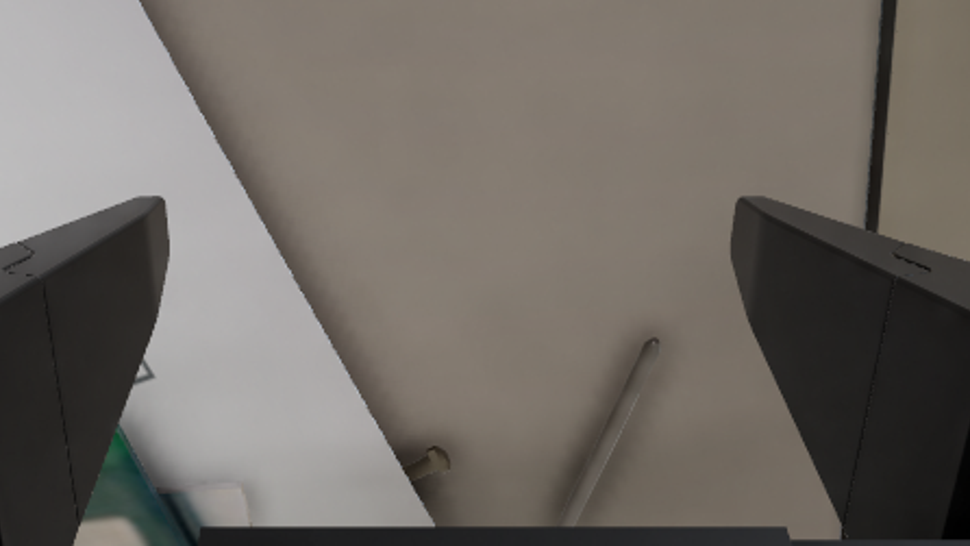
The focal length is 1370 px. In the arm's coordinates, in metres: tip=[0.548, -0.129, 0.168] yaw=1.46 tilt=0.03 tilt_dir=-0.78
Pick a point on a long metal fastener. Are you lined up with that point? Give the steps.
Long metal fastener: at (586, 488)
Where the gripper would land: (445, 9)
Error right in the picture ≈ 0.036 m
Error up in the picture ≈ -0.124 m
Picture right, in the arm's axes = (cos(yaw), sin(yaw)) = (cos(1.46), sin(1.46)) = (0.111, 0.994)
Picture up, in the arm's axes = (-sin(yaw), cos(yaw)) = (-0.994, 0.111)
Move = error right · picture right + error up · picture up = 0.036 · (0.111, 0.994) + (-0.124) · (-0.994, 0.111) = (0.127, 0.022) m
New position = tip + move = (0.548, -0.129) + (0.127, 0.022) = (0.675, -0.107) m
Distance to move = √(0.127² + 0.022²) = 0.129 m
Lined up (within 0.02 m)? 0.129 ≥ 0.02, so no
